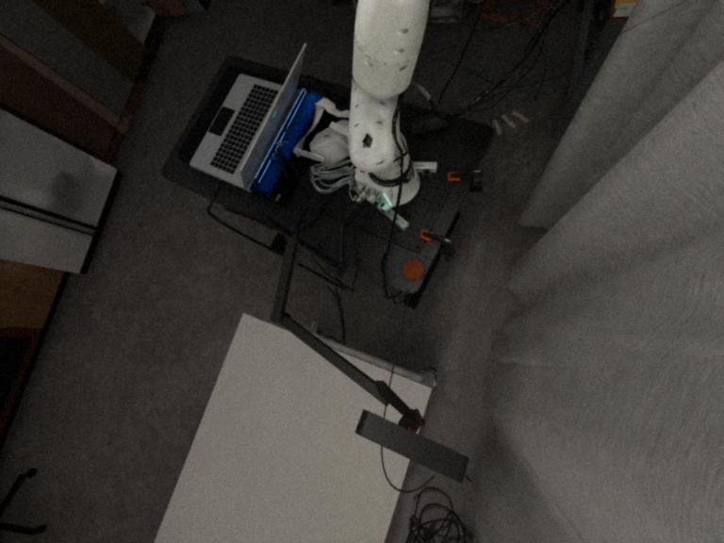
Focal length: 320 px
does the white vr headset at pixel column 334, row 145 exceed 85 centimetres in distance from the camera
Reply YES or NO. YES
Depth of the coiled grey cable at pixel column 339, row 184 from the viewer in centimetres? 110.7 centimetres
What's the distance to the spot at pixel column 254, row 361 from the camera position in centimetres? 121.2 centimetres
